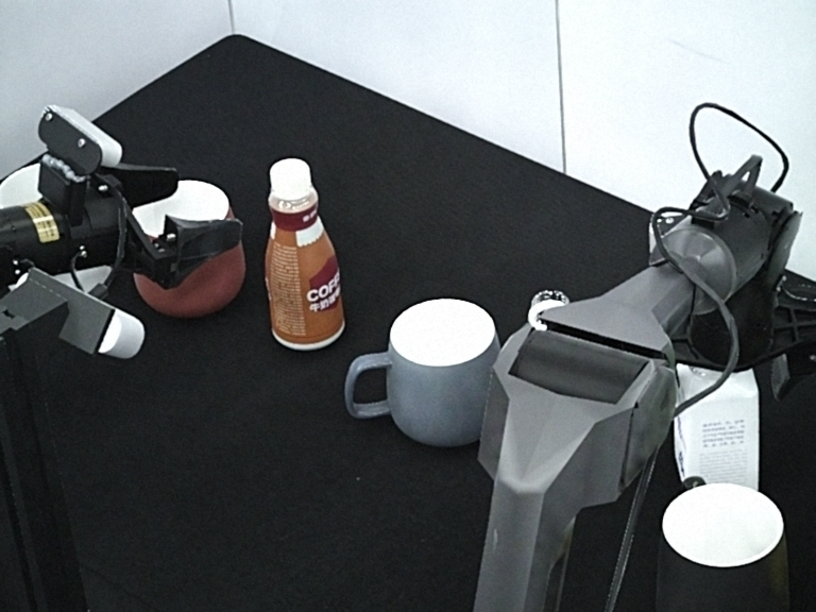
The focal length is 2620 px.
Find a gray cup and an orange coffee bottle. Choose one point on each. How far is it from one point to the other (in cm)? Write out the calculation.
Gray cup: pixel (452, 347), depth ≈ 205.9 cm
Orange coffee bottle: pixel (304, 255), depth ≈ 206.5 cm
Difference in the image plane ≈ 13.7 cm
Depth difference = 206.5 − 205.9 = 0.6 cm
Straight-line distance = √(difference in the image plane² + depth difference²) = √(13.7² + 0.6²) = 13.7 cm
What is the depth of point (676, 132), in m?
2.187
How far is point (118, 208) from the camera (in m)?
1.935
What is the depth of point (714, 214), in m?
1.663
